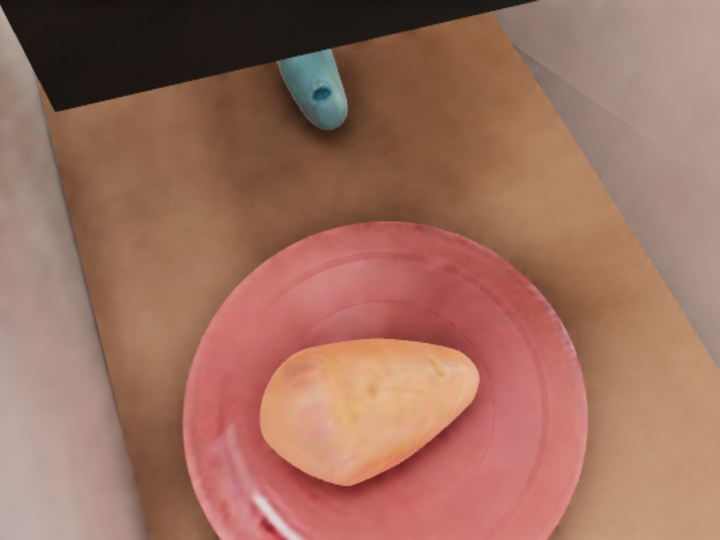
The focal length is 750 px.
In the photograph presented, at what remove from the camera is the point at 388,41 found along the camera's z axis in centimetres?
24.2

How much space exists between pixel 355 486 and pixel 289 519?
0.66 inches

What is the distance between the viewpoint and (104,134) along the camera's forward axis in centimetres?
23.3

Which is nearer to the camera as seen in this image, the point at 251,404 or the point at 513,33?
the point at 251,404

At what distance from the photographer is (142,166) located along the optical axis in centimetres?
22.7

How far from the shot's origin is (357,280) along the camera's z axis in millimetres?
193

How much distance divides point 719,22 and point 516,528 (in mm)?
114

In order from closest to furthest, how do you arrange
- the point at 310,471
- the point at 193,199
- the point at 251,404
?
1. the point at 310,471
2. the point at 251,404
3. the point at 193,199

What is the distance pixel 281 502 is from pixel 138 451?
4.6 centimetres

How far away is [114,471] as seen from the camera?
0.172 metres

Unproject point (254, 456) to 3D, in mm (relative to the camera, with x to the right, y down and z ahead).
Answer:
(-25, 44, 177)

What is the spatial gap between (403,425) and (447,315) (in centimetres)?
4.1

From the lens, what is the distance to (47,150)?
0.224 metres

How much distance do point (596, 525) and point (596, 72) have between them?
0.381ft

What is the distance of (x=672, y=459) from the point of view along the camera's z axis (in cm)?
17.8

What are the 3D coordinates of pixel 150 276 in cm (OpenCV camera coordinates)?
(-5.9, 0.2, 21.2)

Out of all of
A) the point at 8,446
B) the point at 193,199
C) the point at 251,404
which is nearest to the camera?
the point at 8,446

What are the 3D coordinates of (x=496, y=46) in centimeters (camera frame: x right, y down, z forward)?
(4.4, -7.2, 24.0)

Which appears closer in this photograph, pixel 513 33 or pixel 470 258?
pixel 470 258

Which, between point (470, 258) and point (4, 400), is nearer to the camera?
point (4, 400)

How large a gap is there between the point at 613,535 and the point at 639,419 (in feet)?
0.096

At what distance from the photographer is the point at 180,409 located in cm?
19.5

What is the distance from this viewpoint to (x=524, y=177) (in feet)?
0.706
